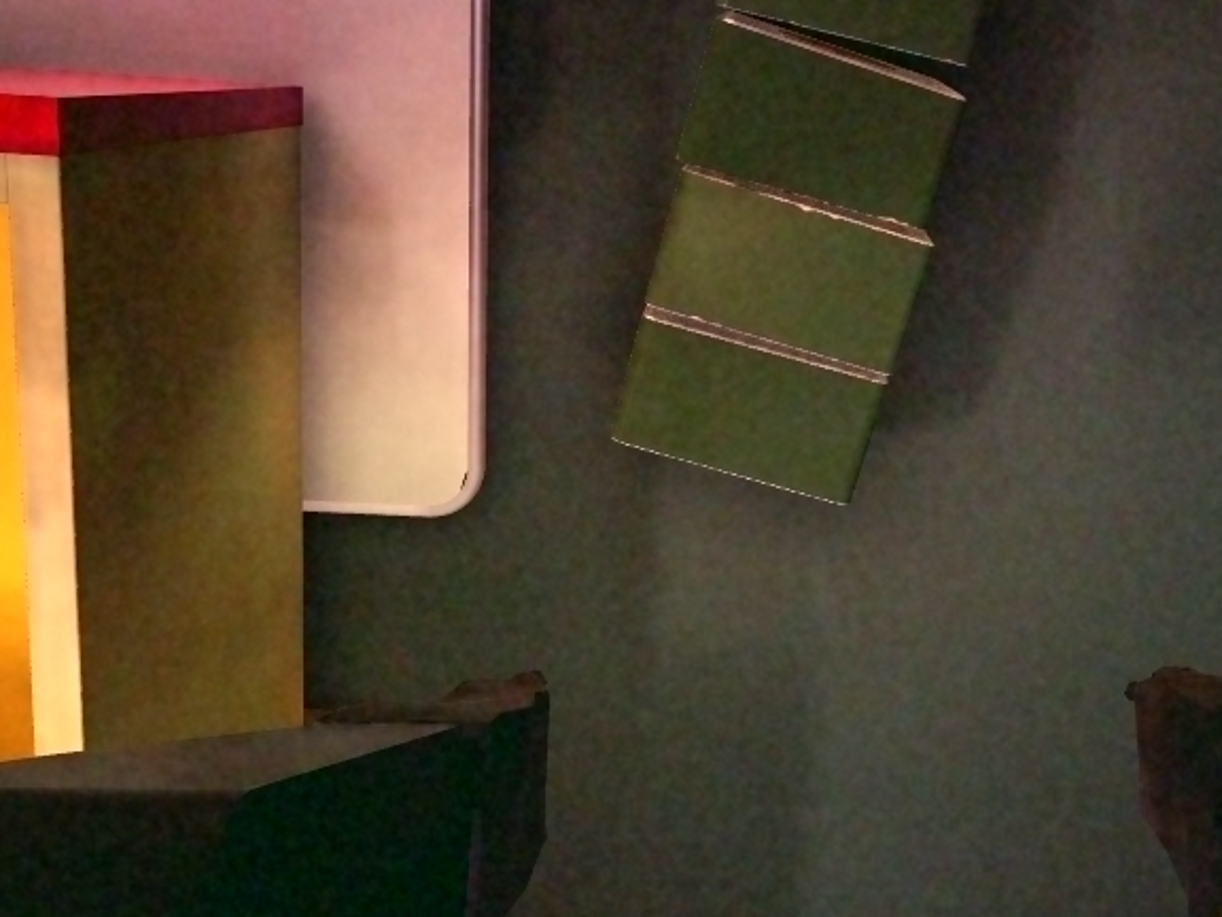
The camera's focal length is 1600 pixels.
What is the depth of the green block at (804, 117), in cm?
22.3
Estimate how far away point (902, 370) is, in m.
0.273
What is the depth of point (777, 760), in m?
0.293
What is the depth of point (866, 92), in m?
0.224
